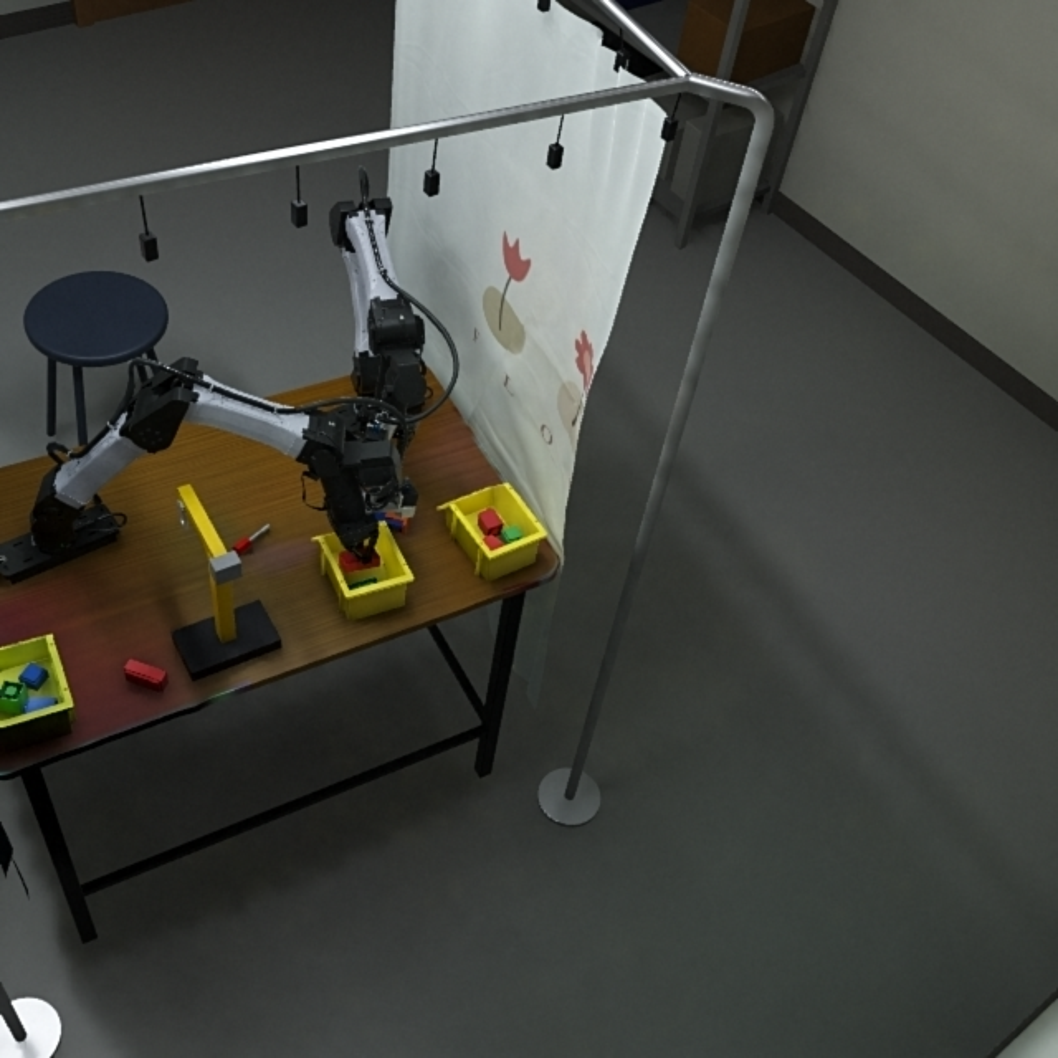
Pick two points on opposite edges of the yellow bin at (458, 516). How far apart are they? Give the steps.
True size ≈ 16.5 cm
Opposite edges: (476, 491), (516, 570)
Size in pixels = √((516 - 476)² + (570 - 491)²) = 89 px
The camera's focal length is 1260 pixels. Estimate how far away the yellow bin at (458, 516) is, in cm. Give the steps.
Depth = focal length × true size / size in pixels = 1260 × 16.5 / 89 = 233.6 cm
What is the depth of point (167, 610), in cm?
205.1
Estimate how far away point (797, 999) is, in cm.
251.6
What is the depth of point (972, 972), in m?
2.597
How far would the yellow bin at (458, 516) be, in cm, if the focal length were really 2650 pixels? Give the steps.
Depth = focal length × true size / size in pixels = 2650 × 16.5 / 89 = 491.3 cm
